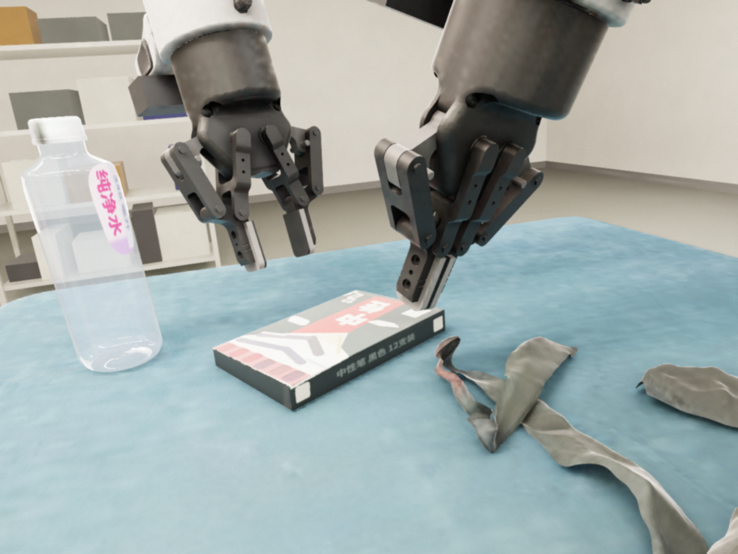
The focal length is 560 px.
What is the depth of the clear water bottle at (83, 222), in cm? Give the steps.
Actual span ≈ 15.8 cm
Opposite edges: (58, 143), (130, 368)
Span in pixels = √((130 − 58)² + (368 − 143)²) = 236 px
Distance from the camera = focal length × actual span ÷ span in pixels = 560 × 15.8 ÷ 236 = 37.5 cm
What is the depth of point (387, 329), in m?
0.392
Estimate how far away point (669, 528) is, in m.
0.207
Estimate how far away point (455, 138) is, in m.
0.269
